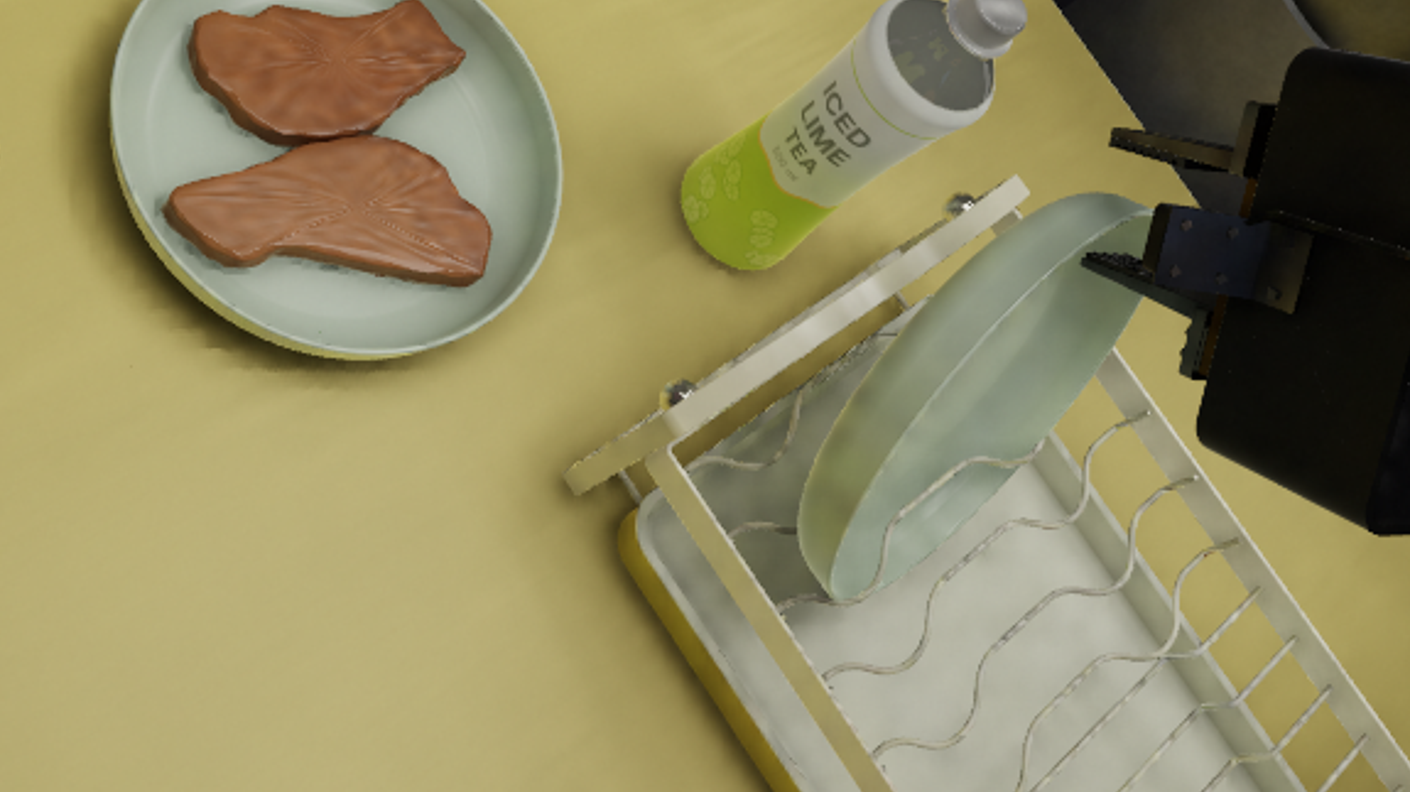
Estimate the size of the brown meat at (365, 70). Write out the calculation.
Actual size ≈ 12.2 cm
Edges: (196, 80), (457, 66)
Apparent size = sqrt((457 - 196)^2 + (80 - 66)^2) = 261 px
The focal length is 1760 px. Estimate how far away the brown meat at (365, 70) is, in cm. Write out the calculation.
Depth = focal length * actual size / apparent size = 1760 * 12.2 / 261 = 82.3 cm
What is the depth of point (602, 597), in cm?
75.1
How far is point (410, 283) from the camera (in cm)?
76.9
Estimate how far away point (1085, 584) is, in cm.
84.8
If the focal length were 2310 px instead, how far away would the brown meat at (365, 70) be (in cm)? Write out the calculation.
Depth = focal length * actual size / apparent size = 2310 * 12.2 / 261 = 108.0 cm
